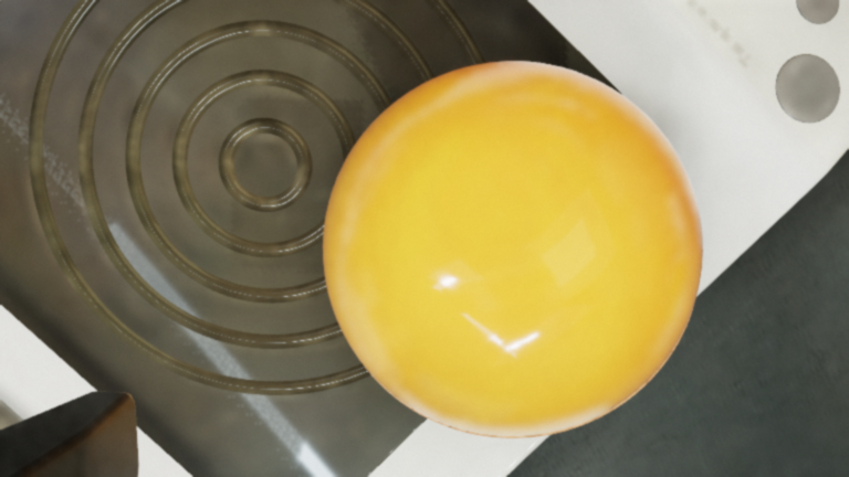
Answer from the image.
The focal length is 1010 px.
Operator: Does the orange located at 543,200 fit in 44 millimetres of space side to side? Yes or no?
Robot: no
